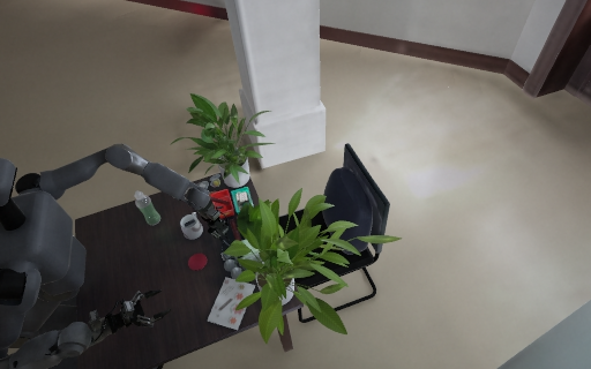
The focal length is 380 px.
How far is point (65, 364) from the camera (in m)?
1.948
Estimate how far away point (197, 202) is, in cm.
160.9
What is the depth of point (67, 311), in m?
1.908
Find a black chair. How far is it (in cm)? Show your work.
Location: (356, 163)
Edges: (349, 143), (385, 231)
Apparent span = √((385 - 349)² + (231 - 143)²) = 95 px
Physical span ≈ 48.9 cm
Depth = focal length × physical span / apparent span = 380 × 48.9 / 95 = 195.6 cm
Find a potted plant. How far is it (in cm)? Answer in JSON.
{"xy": [277, 285], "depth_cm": 119.6}
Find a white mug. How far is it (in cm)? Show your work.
Location: (192, 235)
Edges: (186, 215), (196, 238)
Apparent span = √((196 - 186)² + (238 - 215)²) = 25 px
Physical span ≈ 12.5 cm
Depth = focal length × physical span / apparent span = 380 × 12.5 / 25 = 190.0 cm
